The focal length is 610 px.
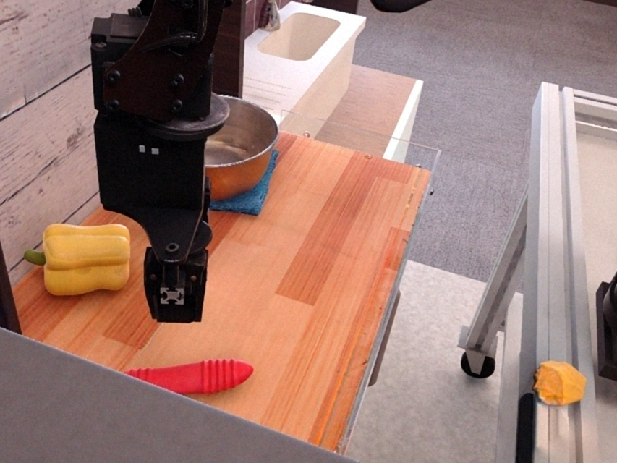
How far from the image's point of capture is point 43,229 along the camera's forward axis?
1.463ft

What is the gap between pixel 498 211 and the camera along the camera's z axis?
155.0cm

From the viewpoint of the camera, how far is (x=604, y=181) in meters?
0.710

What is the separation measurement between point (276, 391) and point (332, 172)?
258mm

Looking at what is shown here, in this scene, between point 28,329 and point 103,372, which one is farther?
point 28,329

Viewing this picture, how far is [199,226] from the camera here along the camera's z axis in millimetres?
293

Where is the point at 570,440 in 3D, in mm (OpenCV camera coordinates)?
(167, 133, 395)

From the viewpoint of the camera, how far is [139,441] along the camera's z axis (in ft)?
0.382

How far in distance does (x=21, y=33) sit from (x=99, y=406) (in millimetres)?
321

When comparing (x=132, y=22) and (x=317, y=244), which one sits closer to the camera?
(x=132, y=22)

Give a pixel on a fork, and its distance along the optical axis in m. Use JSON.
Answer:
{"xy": [192, 382], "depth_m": 0.372}

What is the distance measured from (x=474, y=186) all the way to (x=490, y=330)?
0.671m

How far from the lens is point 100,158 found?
266 mm

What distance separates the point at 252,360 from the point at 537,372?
0.195 meters

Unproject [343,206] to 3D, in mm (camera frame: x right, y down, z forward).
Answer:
(31, -22, 544)

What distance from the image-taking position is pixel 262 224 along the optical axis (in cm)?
51.3

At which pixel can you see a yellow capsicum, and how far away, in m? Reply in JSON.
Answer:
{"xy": [102, 257], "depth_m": 0.415}

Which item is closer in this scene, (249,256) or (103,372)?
(103,372)

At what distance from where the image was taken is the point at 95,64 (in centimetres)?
23.7
